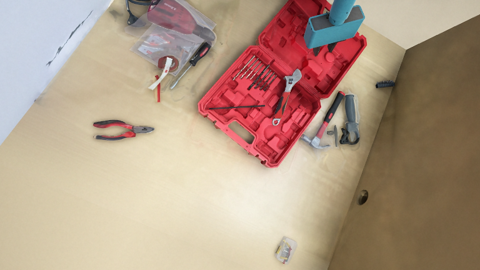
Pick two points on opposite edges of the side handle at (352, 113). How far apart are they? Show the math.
Physical size ≈ 17.2 cm
Edges: (349, 144), (354, 94)
Size in the image = √((354 − 349)² + (144 − 94)²) = 50 px
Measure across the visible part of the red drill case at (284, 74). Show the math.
Physical size ≈ 29.2 cm
Edges: (248, 46), (320, 103)
Size in the image = √((320 − 248)² + (103 − 46)²) = 92 px
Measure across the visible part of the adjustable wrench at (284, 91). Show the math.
Physical size ≈ 16.8 cm
Edges: (273, 116), (296, 68)
Size in the image = √((296 − 273)² + (116 − 68)²) = 53 px
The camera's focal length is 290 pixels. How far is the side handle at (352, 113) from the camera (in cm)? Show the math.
Depth = focal length × physical size / size in the image = 290 × 17.2 / 50 = 99.8 cm
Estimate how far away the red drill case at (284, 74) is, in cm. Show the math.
Depth = focal length × physical size / size in the image = 290 × 29.2 / 92 = 92.0 cm
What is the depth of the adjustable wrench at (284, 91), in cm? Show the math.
Depth = focal length × physical size / size in the image = 290 × 16.8 / 53 = 91.9 cm
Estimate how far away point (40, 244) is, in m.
0.76
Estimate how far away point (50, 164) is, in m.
0.78
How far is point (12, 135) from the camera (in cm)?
76.8
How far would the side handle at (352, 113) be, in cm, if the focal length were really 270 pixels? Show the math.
Depth = focal length × physical size / size in the image = 270 × 17.2 / 50 = 92.9 cm
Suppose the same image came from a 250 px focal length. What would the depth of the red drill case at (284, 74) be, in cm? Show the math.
Depth = focal length × physical size / size in the image = 250 × 29.2 / 92 = 79.3 cm
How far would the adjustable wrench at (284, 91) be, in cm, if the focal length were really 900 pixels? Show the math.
Depth = focal length × physical size / size in the image = 900 × 16.8 / 53 = 285.3 cm
